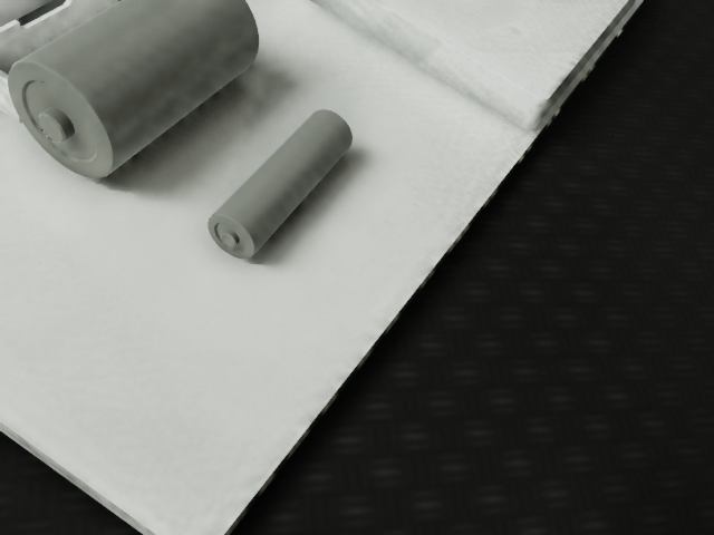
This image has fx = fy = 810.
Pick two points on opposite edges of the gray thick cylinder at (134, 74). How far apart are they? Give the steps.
Physical size ≈ 6.6 cm
Opposite edges: (32, 135), (249, 8)
Size in pixels = √((249 - 32)² + (135 - 8)²) = 251 px
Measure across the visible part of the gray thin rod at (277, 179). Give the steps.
Physical size ≈ 1.4 cm
Opposite edges: (262, 165), (301, 201)
Size in pixels = √((301 - 262)² + (201 - 165)²) = 53 px
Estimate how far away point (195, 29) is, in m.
0.207
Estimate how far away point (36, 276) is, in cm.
18.7
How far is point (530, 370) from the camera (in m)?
0.216
